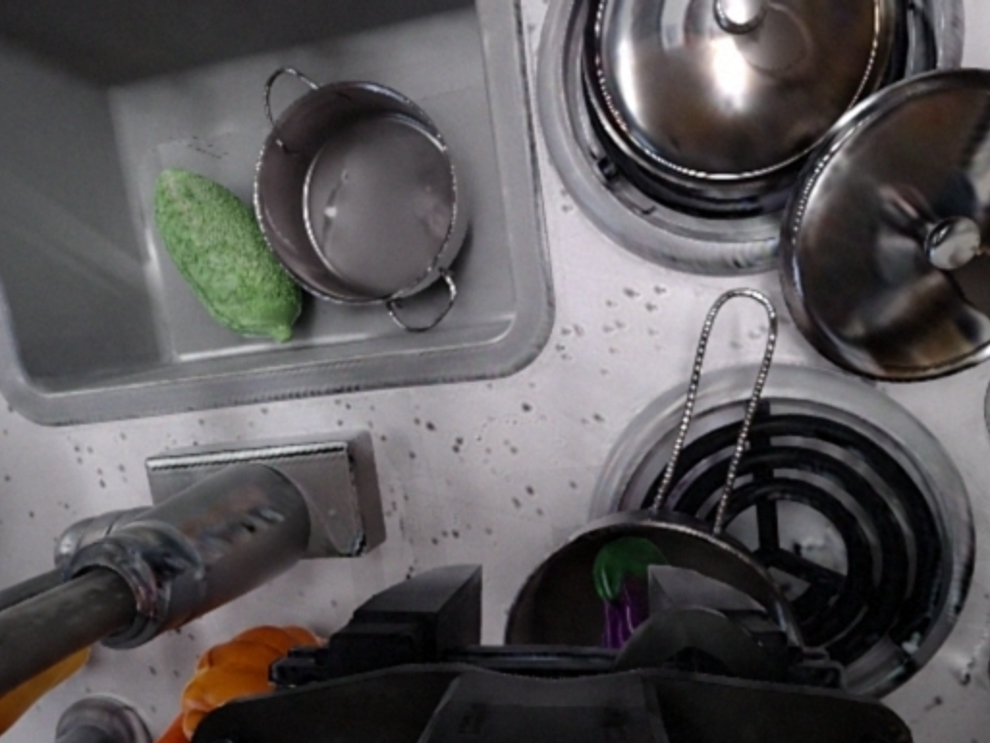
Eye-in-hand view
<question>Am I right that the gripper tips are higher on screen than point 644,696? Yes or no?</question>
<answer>yes</answer>
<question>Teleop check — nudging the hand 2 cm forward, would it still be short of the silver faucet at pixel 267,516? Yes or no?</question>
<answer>yes</answer>
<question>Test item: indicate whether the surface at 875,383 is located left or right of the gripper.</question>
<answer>right</answer>
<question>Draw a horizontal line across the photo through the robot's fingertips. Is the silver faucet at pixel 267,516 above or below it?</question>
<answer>above</answer>
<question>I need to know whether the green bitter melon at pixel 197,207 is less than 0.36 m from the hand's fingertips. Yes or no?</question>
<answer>yes</answer>
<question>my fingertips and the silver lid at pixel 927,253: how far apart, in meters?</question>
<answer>0.143 m</answer>
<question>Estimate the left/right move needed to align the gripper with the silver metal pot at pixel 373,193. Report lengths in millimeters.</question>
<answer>left 97 mm</answer>
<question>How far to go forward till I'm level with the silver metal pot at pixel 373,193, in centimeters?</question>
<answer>12.1 cm</answer>
